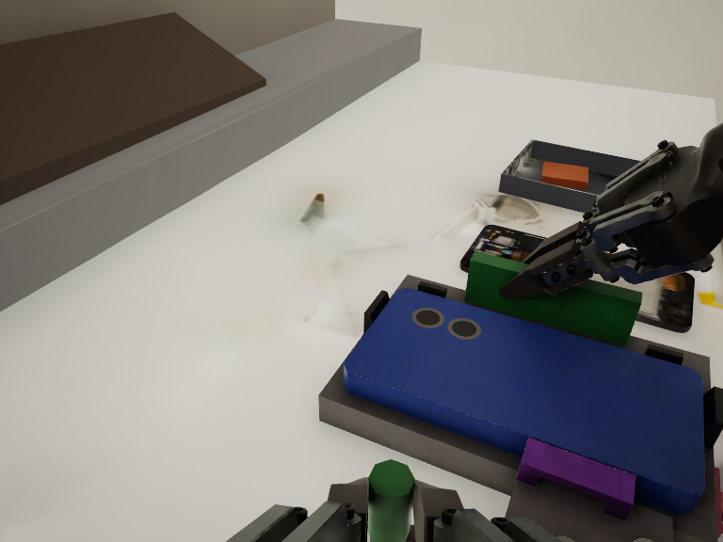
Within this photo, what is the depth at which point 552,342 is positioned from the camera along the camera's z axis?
315 millimetres

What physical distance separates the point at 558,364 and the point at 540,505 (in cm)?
8.2

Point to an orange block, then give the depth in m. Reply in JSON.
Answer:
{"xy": [556, 173], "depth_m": 0.565}

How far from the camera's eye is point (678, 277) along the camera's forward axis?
42.5cm

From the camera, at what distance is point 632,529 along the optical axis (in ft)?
0.769

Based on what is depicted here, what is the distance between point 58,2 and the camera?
1.735 feet

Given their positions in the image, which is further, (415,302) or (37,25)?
(37,25)

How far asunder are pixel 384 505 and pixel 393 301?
15.6cm

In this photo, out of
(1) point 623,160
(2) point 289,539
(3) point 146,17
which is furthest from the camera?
(3) point 146,17

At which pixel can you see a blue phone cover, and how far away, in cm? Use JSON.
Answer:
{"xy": [481, 390], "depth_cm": 28.4}

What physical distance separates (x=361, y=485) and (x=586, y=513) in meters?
0.112

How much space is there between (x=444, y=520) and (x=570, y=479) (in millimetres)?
111

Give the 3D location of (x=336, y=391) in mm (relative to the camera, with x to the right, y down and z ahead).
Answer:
(-13, 65, 304)

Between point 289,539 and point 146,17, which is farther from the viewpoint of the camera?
point 146,17

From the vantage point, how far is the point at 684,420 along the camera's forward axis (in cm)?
27.0

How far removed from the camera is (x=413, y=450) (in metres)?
0.290

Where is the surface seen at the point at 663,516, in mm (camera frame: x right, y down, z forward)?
(127, 104, 239)

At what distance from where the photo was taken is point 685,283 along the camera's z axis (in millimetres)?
418

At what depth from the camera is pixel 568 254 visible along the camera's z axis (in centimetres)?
31.1
